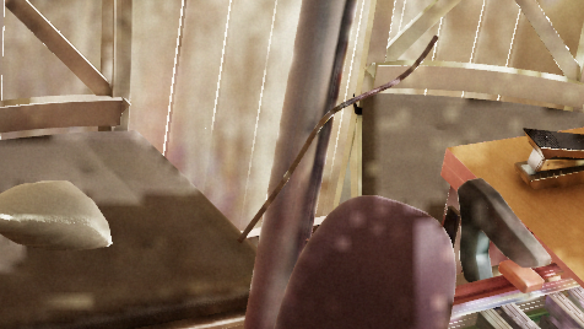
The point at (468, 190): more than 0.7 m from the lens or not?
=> yes
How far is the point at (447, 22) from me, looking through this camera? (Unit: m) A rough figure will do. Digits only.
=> 2.7
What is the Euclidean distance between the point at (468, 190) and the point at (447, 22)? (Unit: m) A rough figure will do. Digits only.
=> 1.3
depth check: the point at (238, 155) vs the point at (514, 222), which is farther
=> point at (238, 155)
